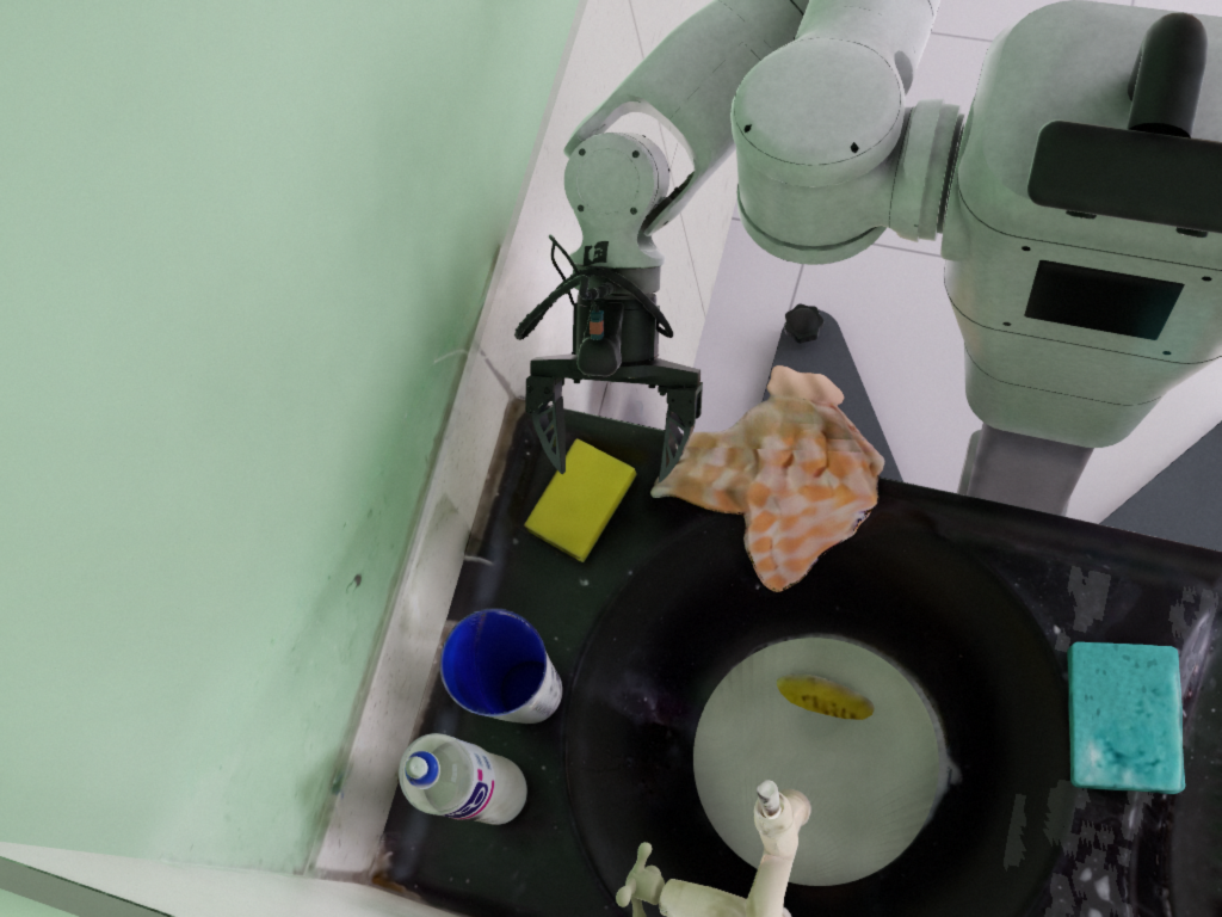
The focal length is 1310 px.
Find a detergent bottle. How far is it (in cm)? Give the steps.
Location: (489, 776)
Edges: (450, 817), (475, 745)
Span in pixels = √((475 − 450)² + (817 − 745)²) = 76 px
Physical span ≈ 6.5 cm
Depth = focal length × physical span ÷ span in pixels = 1310 × 6.5 ÷ 76 = 112.0 cm
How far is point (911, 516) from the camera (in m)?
1.279
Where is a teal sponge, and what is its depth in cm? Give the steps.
Location: (1141, 714)
Edges: (1124, 643), (1127, 790)
Span in pixels = √((1127 − 1124)² + (790 − 643)²) = 147 px
Physical span ≈ 12.9 cm
Depth = focal length × physical span ÷ span in pixels = 1310 × 12.9 ÷ 147 = 115.0 cm
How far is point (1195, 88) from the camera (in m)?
0.708
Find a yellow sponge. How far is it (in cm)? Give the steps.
Location: (575, 529)
Edges: (553, 545), (607, 455)
Span in pixels = √((607 − 553)² + (545 − 455)²) = 105 px
Physical span ≈ 10.7 cm
Depth = focal length × physical span ÷ span in pixels = 1310 × 10.7 ÷ 105 = 133.5 cm
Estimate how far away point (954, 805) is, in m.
1.319
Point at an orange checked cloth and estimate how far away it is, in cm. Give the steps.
Location: (781, 449)
Edges: (729, 428), (856, 529)
Span in pixels = √((856 − 729)² + (529 − 428)²) = 162 px
Physical span ≈ 16.1 cm
Depth = focal length × physical span ÷ span in pixels = 1310 × 16.1 ÷ 162 = 130.2 cm
